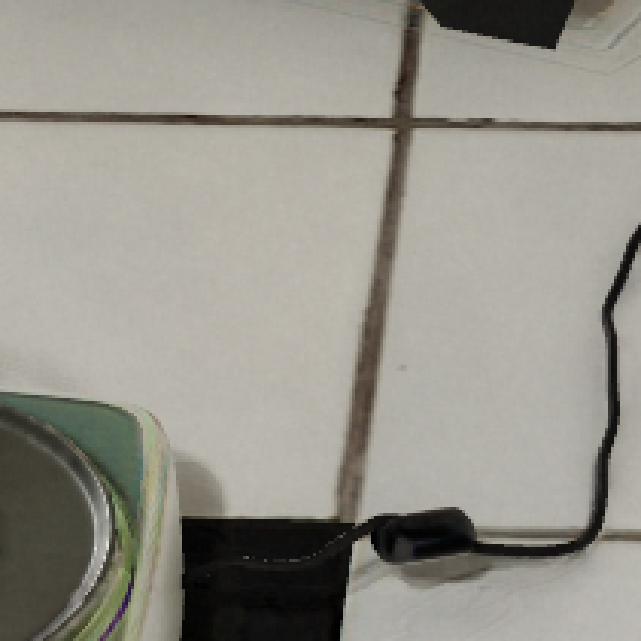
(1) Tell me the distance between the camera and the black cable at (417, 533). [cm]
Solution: 124
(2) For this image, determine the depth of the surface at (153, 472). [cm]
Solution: 122
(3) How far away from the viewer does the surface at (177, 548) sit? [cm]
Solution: 123
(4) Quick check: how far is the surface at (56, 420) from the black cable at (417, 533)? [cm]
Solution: 9
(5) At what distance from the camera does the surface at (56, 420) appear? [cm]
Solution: 124
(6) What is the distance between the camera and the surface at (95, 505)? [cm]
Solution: 119
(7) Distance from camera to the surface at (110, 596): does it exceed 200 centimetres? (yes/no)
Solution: No.
